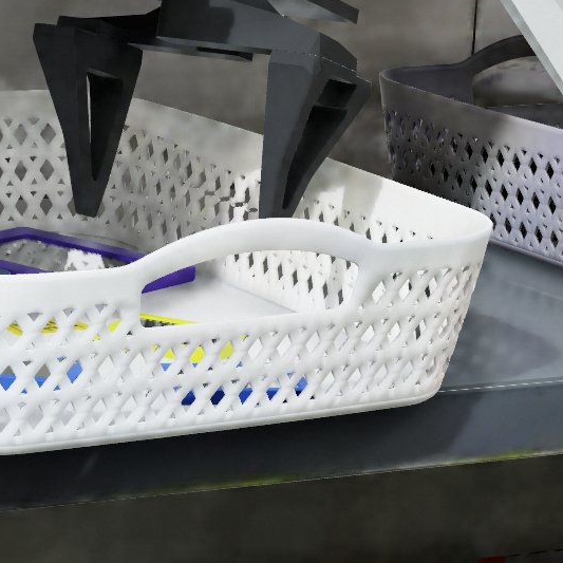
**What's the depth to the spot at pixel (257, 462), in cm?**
~109.8 centimeters.

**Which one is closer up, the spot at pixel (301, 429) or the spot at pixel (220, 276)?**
The spot at pixel (301, 429).

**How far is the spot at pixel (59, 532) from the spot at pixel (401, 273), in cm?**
~50.0 centimeters.

